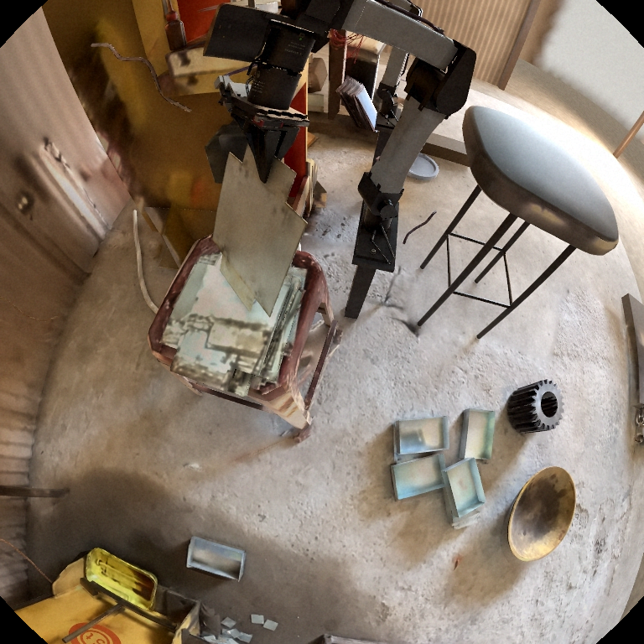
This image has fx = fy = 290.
[INFO] lens-to-yellow bowl at <553, 508> distance: 0.795 metres
[INFO] point <521, 363> distance from viewpoint: 1.079 metres
[INFO] viewer distance to the dark grey stool at <525, 154>: 0.499 metres
[INFO] est. distance point <521, 363> to the oil bottle at <178, 39>: 1.600 metres
[INFO] estimated depth of the grey metal sheet at <247, 251>: 0.448 metres
[INFO] larger camera distance the red stool at <314, 295> or the dark steel gear at <527, 406>: the dark steel gear
[INFO] distance between point <329, 379> and the dark grey stool at <525, 154>: 0.932 metres
